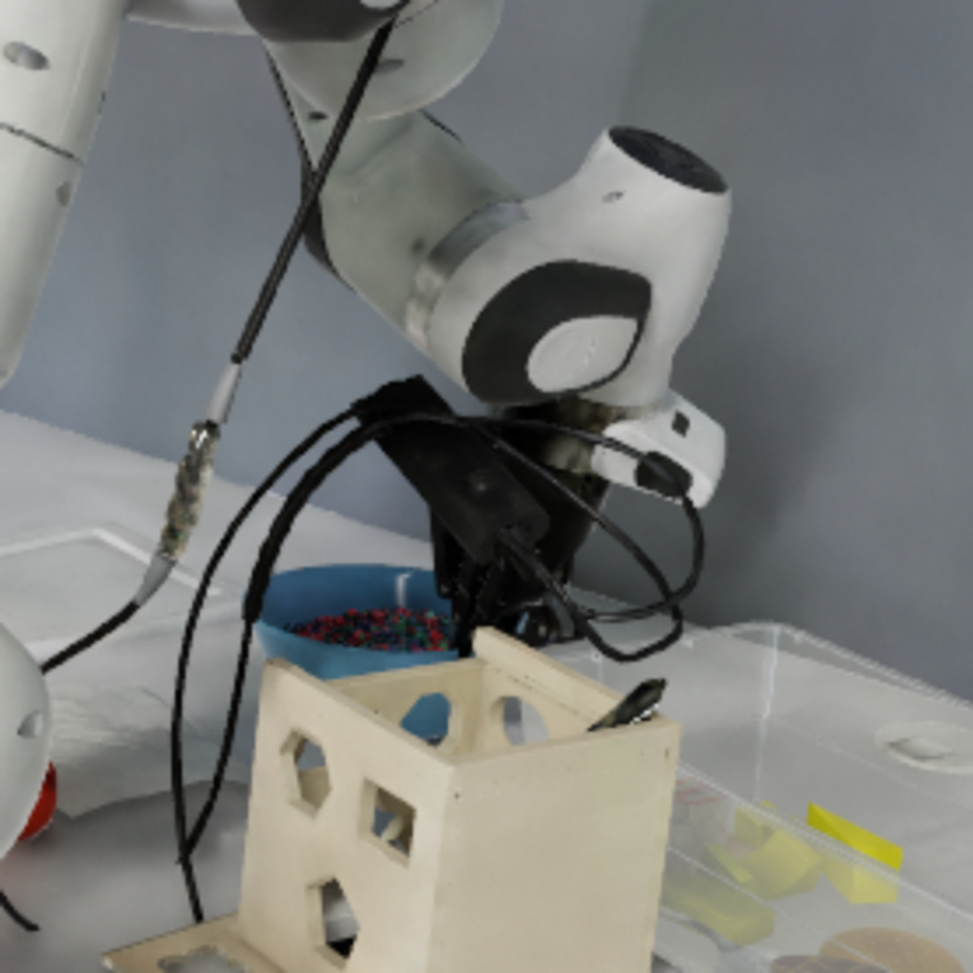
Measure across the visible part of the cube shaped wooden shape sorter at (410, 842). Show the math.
Actual span ~ 19.5 cm
Opposite edges: (249, 827), (664, 867)
Span in pixels = sqrt((664 - 249)**2 + (867 - 827)**2) = 417 px
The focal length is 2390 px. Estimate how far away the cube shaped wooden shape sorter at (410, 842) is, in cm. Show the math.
Distance from the camera = focal length * actual span / span in pixels = 2390 * 19.5 / 417 = 111.8 cm
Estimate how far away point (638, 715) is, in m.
1.095
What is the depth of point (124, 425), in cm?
207.0
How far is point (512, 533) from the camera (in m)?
1.203
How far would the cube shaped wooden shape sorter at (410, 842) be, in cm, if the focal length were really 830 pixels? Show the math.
Distance from the camera = focal length * actual span / span in pixels = 830 * 19.5 / 417 = 38.8 cm
